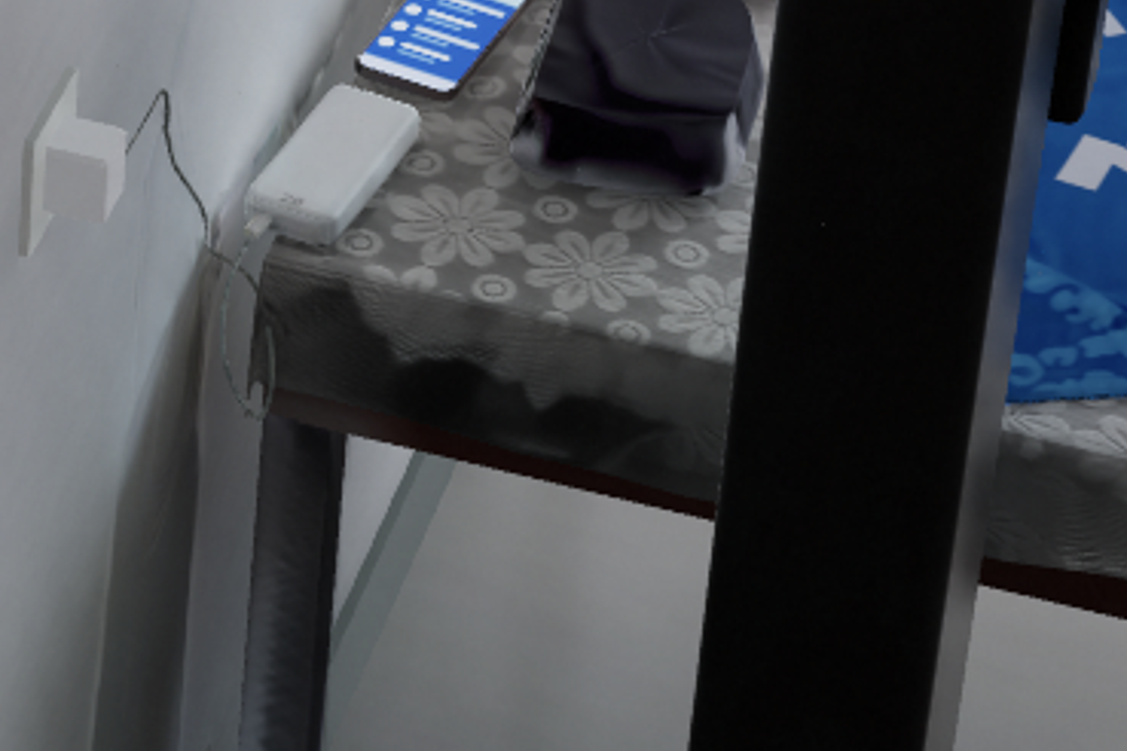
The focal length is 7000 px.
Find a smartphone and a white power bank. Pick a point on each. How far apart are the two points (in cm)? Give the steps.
Smartphone: at (429, 38), depth ≈ 485.4 cm
White power bank: at (334, 184), depth ≈ 468.1 cm
Difference across the image ≈ 11.7 cm
Depth difference = 485.4 − 468.1 = 17.3 cm
Total distance = √(difference across the image² + depth difference²) = √(11.7² + 17.3²) = 20.9 cm
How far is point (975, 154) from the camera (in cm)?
410.3
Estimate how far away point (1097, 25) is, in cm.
425.2
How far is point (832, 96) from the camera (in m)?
4.109
